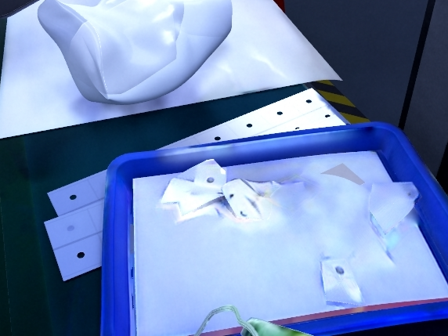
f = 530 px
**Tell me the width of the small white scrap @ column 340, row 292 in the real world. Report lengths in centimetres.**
2.9

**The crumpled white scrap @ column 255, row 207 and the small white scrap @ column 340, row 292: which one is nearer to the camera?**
small white scrap

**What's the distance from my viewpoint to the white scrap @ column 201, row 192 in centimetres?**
57.6

